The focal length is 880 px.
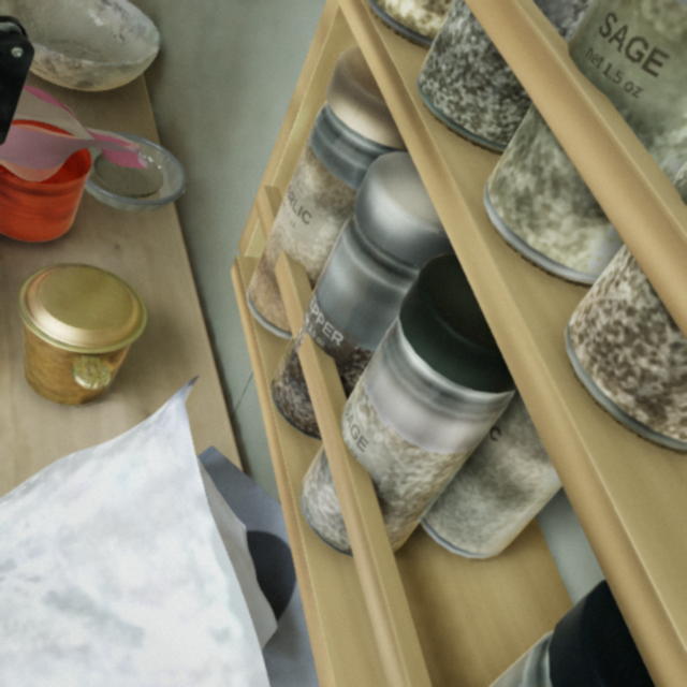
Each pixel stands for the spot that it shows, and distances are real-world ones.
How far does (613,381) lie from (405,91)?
11.1 centimetres

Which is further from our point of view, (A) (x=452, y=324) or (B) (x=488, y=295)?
(A) (x=452, y=324)

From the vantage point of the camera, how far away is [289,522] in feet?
0.958

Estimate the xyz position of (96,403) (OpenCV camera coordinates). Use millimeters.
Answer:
(-157, 38, 556)

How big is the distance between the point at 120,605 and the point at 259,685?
56 millimetres

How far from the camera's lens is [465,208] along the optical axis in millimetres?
206

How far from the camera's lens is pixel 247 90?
60.8cm

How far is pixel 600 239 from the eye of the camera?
0.618ft

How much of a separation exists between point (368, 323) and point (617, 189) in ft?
0.409

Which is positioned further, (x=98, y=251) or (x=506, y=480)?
(x=98, y=251)

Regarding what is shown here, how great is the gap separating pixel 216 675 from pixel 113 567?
0.053m

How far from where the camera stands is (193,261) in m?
0.703

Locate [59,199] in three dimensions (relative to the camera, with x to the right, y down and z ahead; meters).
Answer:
(-0.196, -0.100, 0.605)

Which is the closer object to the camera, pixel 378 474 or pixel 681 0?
pixel 681 0

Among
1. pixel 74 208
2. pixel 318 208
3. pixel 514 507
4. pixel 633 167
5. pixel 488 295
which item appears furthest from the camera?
pixel 74 208

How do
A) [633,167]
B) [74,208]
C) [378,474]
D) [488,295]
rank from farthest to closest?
[74,208] > [378,474] > [488,295] > [633,167]

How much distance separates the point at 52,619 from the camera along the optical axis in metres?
0.293

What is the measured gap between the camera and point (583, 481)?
0.526ft

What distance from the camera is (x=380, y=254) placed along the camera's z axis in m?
0.260

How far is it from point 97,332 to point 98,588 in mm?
225

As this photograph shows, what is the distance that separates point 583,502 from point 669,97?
7.8cm

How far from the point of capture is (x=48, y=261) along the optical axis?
627 millimetres

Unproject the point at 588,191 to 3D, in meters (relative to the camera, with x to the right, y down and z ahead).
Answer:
(0.051, -0.032, 0.182)
